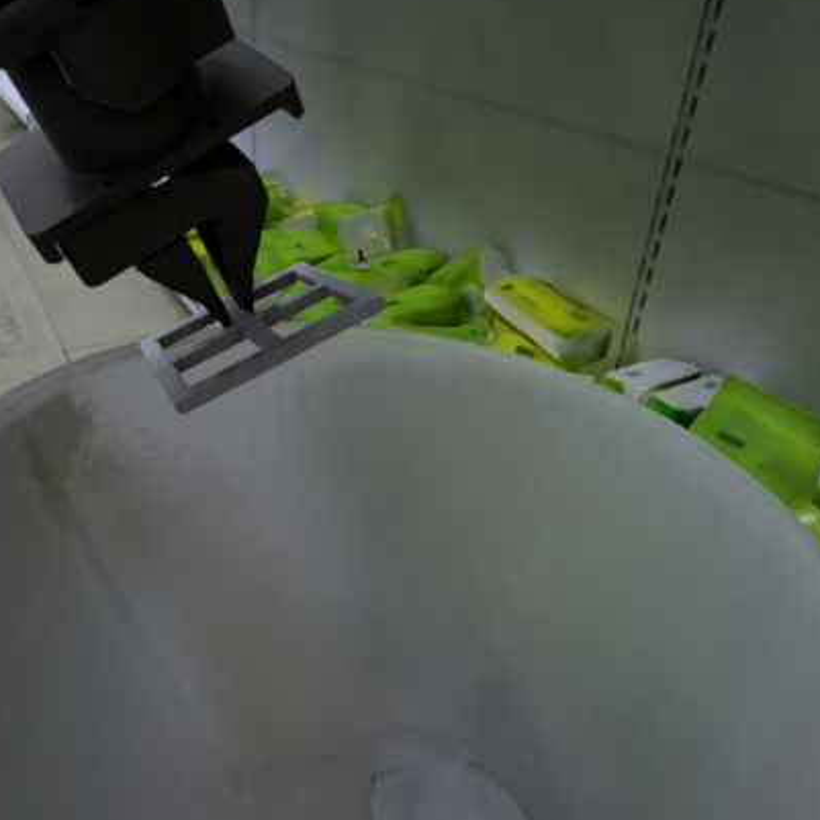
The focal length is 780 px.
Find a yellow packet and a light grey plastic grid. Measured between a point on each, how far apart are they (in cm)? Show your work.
Yellow packet: pixel (555, 330), depth ≈ 71.4 cm
Light grey plastic grid: pixel (250, 330), depth ≈ 31.0 cm
Offset across the image ≈ 25.1 cm
Depth offset = 71.4 - 31.0 = 40.4 cm
Distance = √(offset across the image² + depth offset²) = √(25.1² + 40.4²) = 47.6 cm
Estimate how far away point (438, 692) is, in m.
0.54
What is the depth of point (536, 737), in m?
0.49
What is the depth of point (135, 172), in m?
0.25
